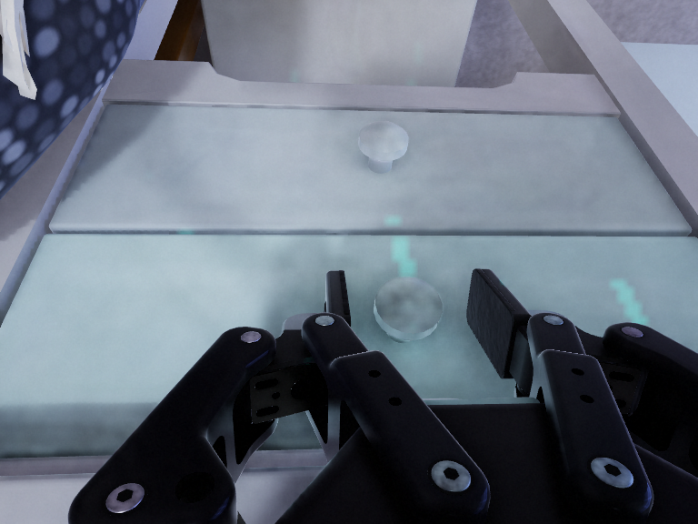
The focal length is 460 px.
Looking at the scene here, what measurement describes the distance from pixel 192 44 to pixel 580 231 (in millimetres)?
576

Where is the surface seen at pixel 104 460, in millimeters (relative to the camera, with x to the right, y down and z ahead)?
(-75, 61, 142)

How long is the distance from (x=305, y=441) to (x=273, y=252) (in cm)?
8.0

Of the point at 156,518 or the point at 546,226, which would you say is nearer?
the point at 156,518

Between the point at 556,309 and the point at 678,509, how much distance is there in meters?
0.121

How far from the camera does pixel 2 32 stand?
13.4cm

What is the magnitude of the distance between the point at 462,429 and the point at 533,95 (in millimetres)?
255

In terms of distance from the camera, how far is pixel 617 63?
1.016ft

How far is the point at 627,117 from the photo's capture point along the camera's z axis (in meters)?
0.272

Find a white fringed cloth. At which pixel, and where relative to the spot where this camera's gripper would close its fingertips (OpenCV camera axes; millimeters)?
(10, 10), offset (-117, -82, -38)

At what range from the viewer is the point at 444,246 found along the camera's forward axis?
20.5 centimetres

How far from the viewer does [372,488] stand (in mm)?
75

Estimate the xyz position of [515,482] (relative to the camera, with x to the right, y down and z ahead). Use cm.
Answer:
(2.8, 3.7, 7.7)

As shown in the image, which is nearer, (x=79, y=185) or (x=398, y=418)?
(x=398, y=418)

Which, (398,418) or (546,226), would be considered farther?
(546,226)

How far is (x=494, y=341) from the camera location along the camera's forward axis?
145 millimetres

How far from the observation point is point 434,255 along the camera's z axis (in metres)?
0.202

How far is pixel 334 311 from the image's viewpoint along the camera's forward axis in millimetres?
132
